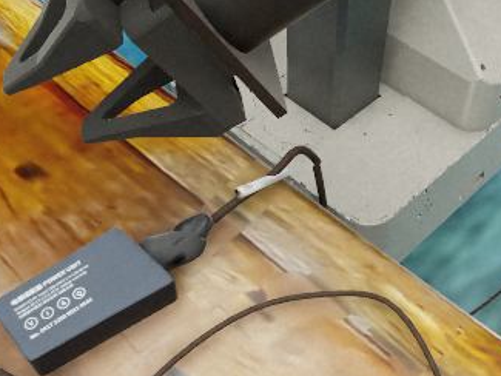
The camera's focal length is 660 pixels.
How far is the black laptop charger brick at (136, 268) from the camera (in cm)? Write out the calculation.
True size ≈ 13.6 cm
Edges: (14, 342), (213, 222)
Apparent size = √((213 − 14)² + (342 − 222)²) = 232 px
Distance = focal length × true size ÷ apparent size = 660 × 13.6 ÷ 232 = 38.7 cm
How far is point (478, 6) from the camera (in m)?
1.036
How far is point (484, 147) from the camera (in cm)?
114.8
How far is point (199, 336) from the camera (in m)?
0.387
